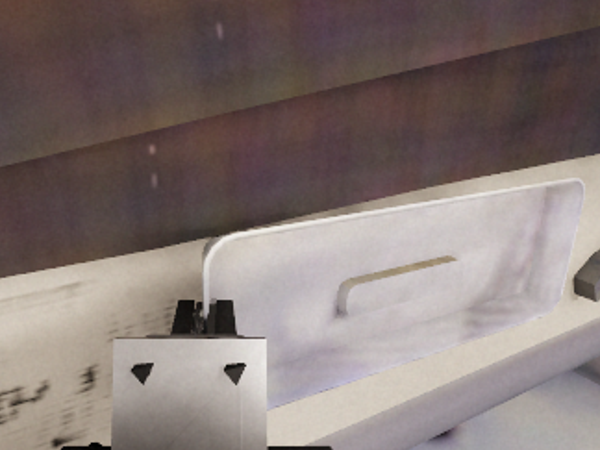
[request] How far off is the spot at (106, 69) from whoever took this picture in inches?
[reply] 7.6 inches
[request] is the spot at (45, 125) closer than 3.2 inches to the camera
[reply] no
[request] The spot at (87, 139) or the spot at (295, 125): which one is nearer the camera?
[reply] the spot at (87, 139)
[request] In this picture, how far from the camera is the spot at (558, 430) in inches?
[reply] 72.1 inches
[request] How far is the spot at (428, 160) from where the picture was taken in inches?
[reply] 12.9 inches
